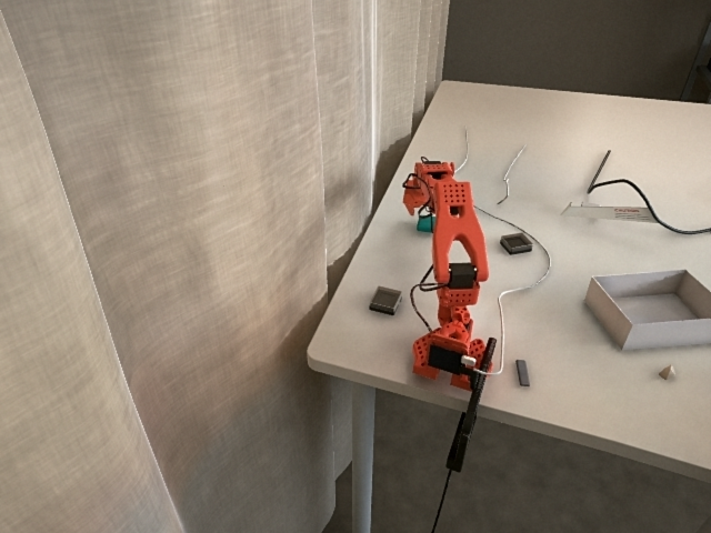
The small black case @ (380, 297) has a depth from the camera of 0.835 metres.
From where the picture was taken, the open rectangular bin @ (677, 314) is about 0.823 metres away.
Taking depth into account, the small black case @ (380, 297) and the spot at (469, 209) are 0.212 metres apart.
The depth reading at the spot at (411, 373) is 0.730 metres.
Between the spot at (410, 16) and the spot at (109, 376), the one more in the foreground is the spot at (109, 376).
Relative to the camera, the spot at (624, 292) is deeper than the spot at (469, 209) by 0.139 metres.
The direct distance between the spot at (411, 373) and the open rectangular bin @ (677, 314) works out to 0.445 metres.
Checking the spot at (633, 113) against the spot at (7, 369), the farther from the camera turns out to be the spot at (633, 113).
